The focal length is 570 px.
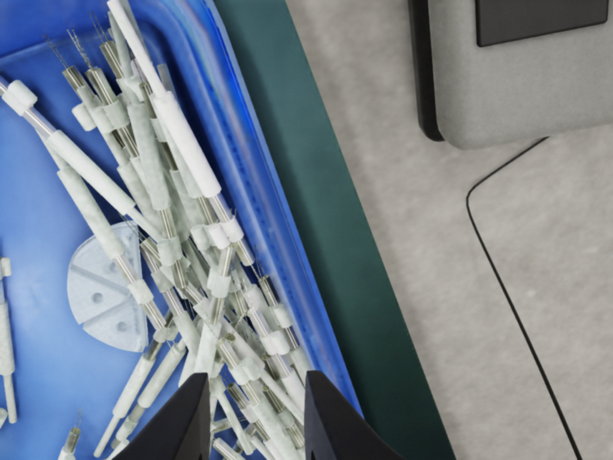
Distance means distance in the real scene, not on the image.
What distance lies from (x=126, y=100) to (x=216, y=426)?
0.332 feet

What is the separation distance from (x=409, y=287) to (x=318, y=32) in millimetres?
467

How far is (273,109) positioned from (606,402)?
1276 millimetres

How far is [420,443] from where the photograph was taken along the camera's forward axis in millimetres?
217

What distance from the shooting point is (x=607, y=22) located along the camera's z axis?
657 millimetres

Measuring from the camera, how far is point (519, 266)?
3.358ft

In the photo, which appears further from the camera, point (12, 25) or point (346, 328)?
point (346, 328)

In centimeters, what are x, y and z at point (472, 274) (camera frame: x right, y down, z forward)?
(29.7, 8.0, 102.4)

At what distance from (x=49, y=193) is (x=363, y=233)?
0.295 feet

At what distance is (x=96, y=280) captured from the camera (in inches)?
6.31

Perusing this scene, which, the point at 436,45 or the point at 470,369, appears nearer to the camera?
the point at 436,45

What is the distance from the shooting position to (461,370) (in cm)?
112.4

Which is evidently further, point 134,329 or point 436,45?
point 436,45

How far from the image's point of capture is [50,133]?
14.3cm

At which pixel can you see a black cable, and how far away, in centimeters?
[544,376], 57.2 centimeters

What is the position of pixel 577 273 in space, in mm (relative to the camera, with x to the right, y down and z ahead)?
(492, 79, 1040)

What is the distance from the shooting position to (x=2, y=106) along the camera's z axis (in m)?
0.15

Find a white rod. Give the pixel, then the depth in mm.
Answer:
[154,168], 141 mm

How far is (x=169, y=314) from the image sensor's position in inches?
6.87
